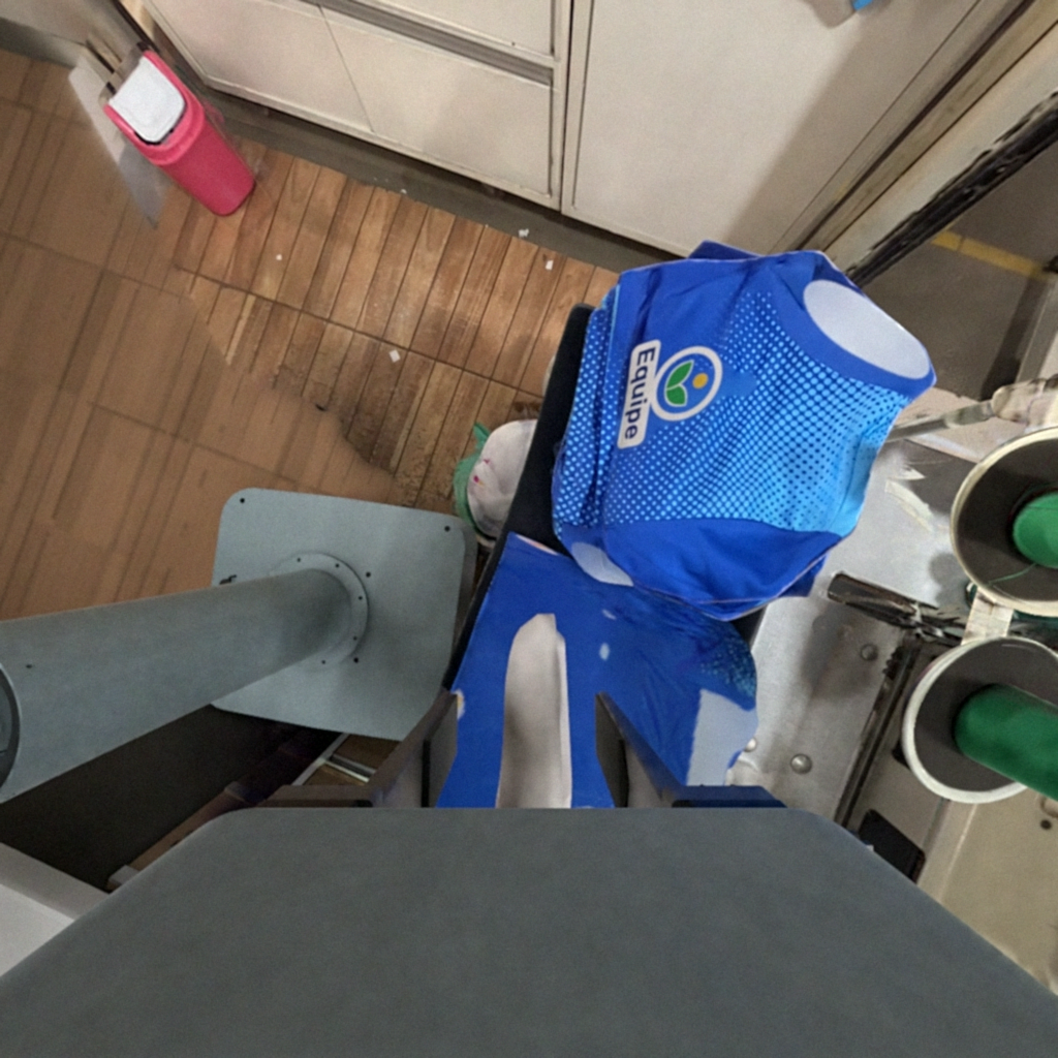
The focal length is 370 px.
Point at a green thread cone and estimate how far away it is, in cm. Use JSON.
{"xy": [1018, 719], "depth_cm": 21.5}
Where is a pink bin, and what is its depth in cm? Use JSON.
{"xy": [136, 109], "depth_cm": 91.2}
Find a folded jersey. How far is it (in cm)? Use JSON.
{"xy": [569, 468], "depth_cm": 33.7}
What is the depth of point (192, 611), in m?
0.487
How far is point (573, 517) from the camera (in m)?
0.339
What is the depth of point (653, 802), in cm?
10.4
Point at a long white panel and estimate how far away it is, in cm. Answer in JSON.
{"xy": [530, 775], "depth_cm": 16.1}
